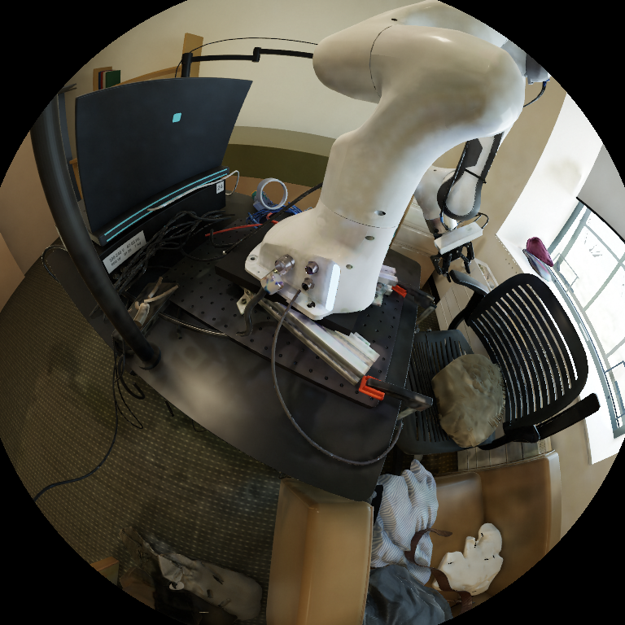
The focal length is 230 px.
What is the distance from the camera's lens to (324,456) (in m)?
0.270

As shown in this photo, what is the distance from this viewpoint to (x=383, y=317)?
0.430 metres

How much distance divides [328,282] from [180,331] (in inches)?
9.83

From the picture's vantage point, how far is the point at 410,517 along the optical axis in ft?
1.202

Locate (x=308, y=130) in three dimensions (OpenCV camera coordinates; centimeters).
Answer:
(-2.8, -136.6, 137.0)

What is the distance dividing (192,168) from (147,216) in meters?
0.163

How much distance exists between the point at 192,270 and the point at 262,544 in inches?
38.77

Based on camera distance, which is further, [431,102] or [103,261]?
[103,261]

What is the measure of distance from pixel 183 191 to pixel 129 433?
99.0cm

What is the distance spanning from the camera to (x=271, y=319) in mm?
380

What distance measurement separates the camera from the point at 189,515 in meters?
0.564

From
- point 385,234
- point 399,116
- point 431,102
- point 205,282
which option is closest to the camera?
point 431,102

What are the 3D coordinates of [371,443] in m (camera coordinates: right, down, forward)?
(0.085, 0.188, 0.291)

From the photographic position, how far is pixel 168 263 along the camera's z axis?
1.418 ft

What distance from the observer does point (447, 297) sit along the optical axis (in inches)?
49.05

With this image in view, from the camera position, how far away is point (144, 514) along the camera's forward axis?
1.628 ft

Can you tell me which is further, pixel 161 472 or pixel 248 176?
pixel 248 176
